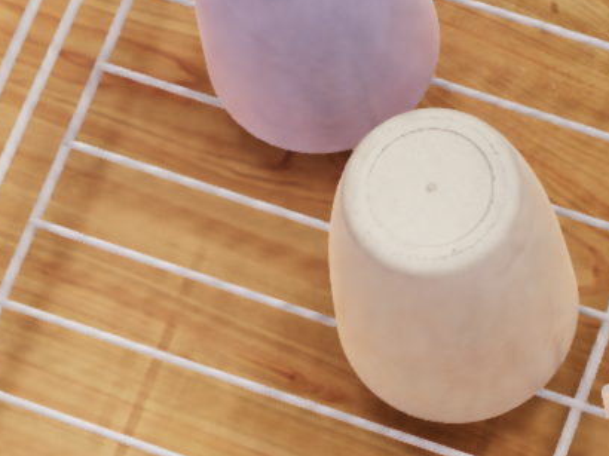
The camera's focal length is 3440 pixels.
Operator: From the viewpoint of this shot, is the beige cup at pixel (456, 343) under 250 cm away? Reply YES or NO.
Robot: YES
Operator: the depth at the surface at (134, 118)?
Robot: 116.9 cm
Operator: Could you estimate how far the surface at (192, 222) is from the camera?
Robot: 115.4 cm
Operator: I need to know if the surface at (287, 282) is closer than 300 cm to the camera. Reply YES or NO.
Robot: YES
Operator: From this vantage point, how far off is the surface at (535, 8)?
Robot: 117.0 cm
